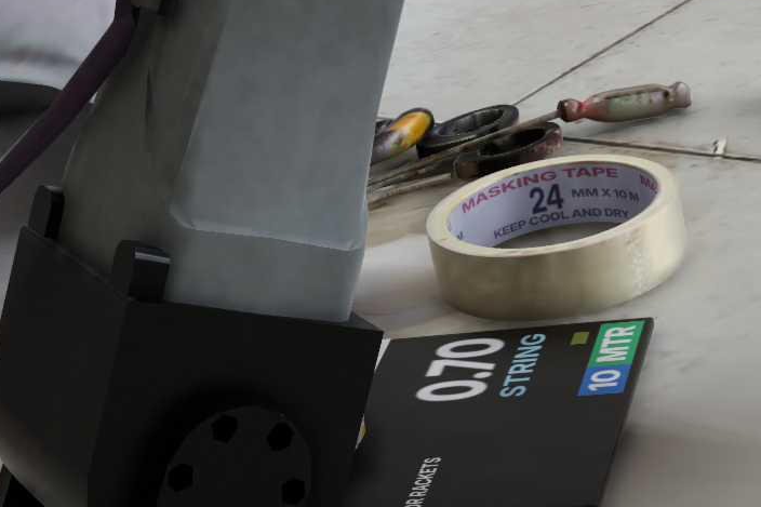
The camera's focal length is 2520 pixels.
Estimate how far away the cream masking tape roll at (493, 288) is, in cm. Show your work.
Real size ≈ 9.0 cm
Edge pixels: (432, 263), (682, 212)
Apparent size = sqrt((682 - 432)^2 + (263 - 212)^2) = 255 px
Distance = focal length * real size / apparent size = 2520 * 9.0 / 255 = 88.9 cm
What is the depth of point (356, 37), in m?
0.55
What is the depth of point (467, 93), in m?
1.11
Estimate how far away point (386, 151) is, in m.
1.02
